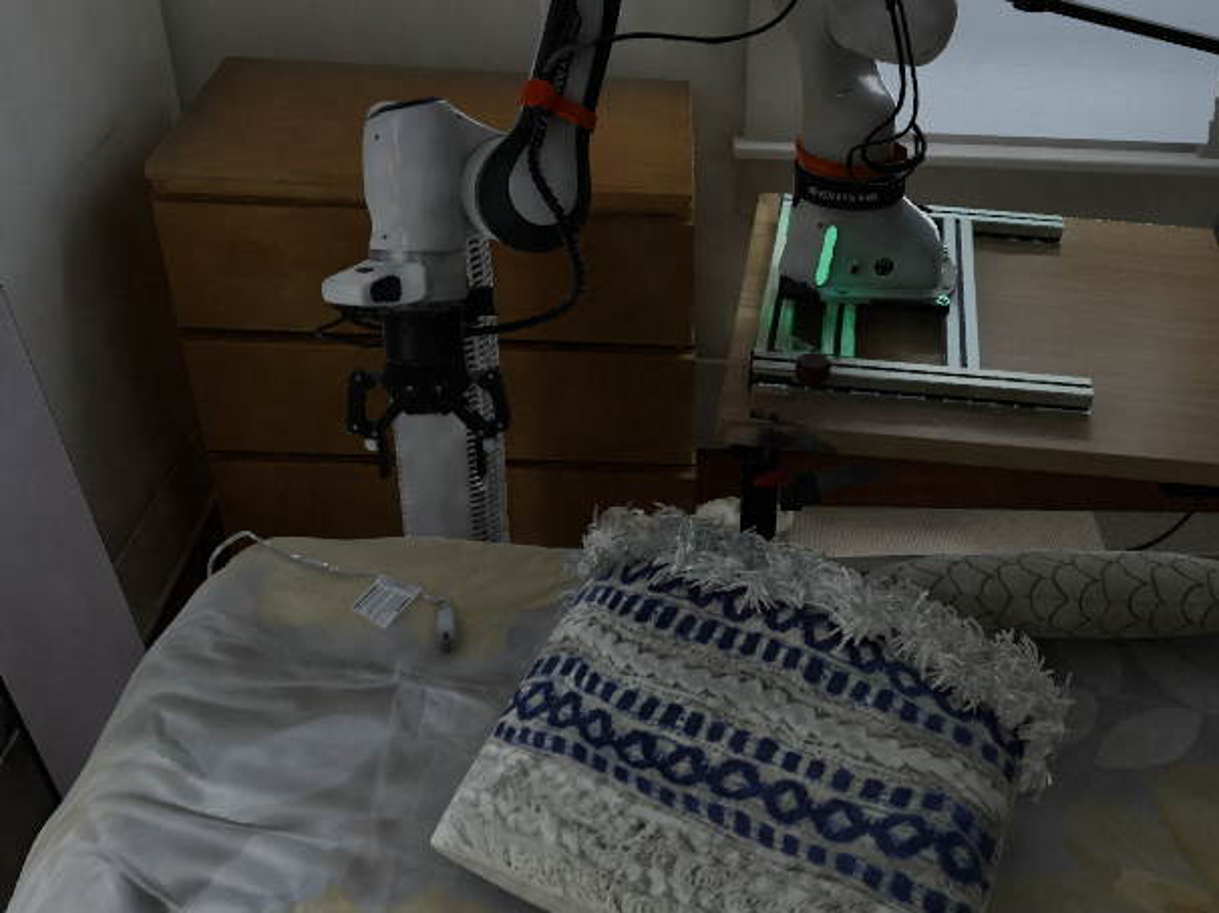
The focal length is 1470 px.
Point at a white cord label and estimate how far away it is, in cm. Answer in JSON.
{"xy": [389, 594], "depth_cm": 147.7}
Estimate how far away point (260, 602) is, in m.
1.447
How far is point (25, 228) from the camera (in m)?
1.977
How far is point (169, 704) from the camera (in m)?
1.317
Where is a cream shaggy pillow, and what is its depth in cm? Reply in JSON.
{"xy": [753, 726], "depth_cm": 114.2}
